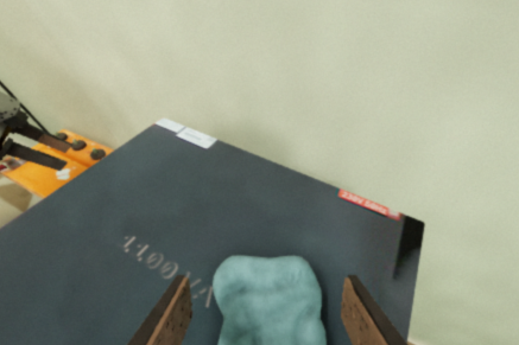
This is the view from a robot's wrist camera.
The surface at (392, 107) sits 21.5 cm from the gripper's fingertips.
Relative to the end effector, the surface at (476, 10) falls on the right.
The forward offset of the surface at (476, 10) from the gripper's fingertips along the gripper's axis is 8.0 cm.
